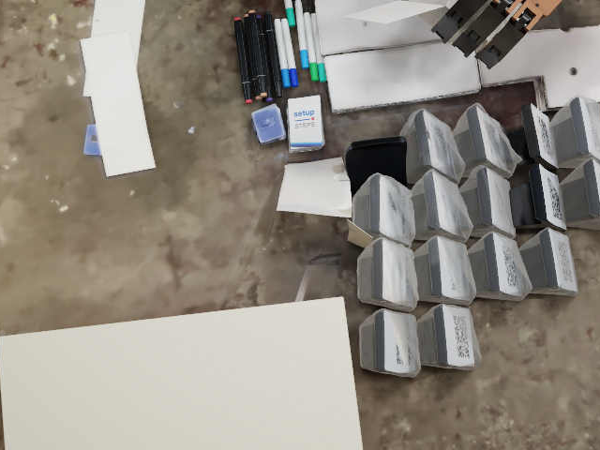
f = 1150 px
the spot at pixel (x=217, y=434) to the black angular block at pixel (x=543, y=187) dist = 2.1 ft
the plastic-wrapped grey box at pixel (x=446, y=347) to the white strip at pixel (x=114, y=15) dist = 2.7 ft
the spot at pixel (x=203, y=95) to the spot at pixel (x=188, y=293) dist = 1.1 ft
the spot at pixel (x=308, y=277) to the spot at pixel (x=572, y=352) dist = 1.5 ft
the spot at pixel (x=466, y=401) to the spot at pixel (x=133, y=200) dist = 2.2 ft
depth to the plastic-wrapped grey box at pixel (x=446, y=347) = 5.9 ft
